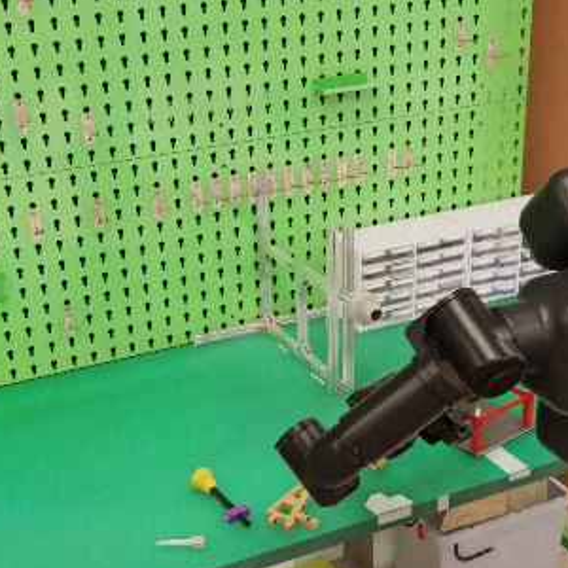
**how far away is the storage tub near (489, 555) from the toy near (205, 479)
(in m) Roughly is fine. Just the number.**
1.1

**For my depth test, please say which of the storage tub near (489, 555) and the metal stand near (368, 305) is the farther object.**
storage tub

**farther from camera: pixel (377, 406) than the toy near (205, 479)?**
no

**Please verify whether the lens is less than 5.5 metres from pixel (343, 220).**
yes

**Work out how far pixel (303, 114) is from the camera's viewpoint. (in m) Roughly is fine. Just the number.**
2.6

